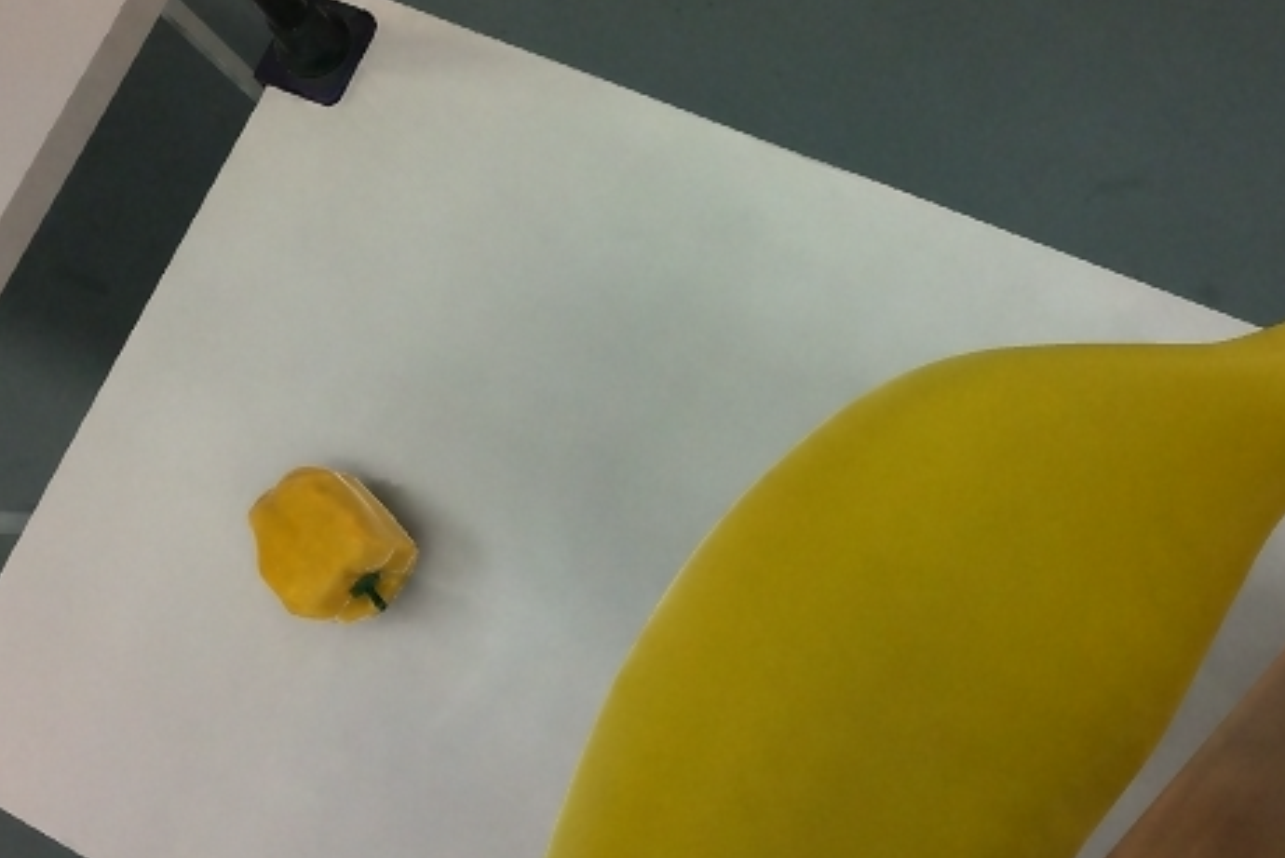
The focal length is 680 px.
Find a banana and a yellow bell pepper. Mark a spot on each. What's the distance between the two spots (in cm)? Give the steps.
Banana: at (808, 736), depth ≈ 4.4 cm
Yellow bell pepper: at (322, 532), depth ≈ 37.4 cm
Gap in the image plane ≈ 21.2 cm
Depth gap = 37.4 − 4.4 = 33.0 cm
Straight-line distance = √(gap in the image plane² + depth gap²) = √(21.2² + 33.0²) = 39.2 cm
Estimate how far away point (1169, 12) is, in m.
1.23
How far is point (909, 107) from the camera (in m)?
1.24
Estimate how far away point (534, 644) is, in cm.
42.1
